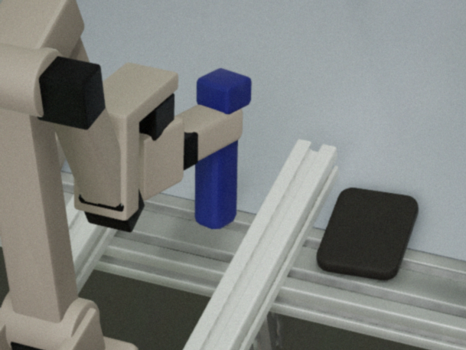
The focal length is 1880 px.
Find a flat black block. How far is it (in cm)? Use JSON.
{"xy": [361, 247], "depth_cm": 128.7}
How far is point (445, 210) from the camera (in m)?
1.321
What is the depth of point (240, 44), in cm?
146.7
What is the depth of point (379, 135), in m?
1.380
